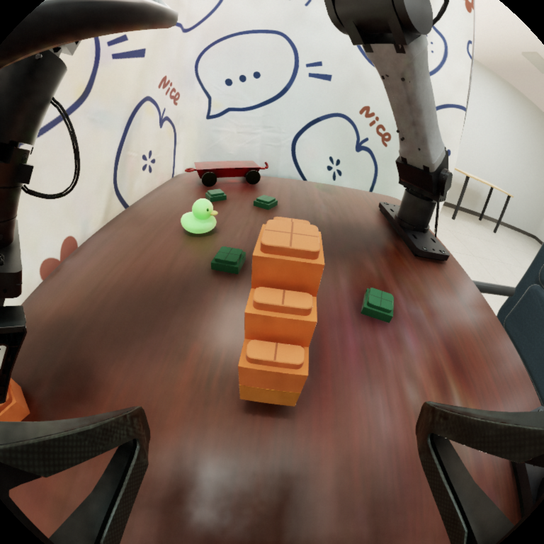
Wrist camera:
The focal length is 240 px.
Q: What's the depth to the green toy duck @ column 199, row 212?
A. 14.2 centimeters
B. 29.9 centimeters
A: B. 29.9 centimeters
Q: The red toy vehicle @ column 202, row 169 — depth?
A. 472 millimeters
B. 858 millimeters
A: A. 472 millimeters
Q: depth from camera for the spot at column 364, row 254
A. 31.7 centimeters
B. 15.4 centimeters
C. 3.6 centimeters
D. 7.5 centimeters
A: A. 31.7 centimeters
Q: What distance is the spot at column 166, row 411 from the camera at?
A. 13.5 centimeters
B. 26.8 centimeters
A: A. 13.5 centimeters
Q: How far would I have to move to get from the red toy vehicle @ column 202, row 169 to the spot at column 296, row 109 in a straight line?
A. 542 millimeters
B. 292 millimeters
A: B. 292 millimeters
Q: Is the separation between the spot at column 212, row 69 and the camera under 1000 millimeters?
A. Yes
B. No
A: A. Yes
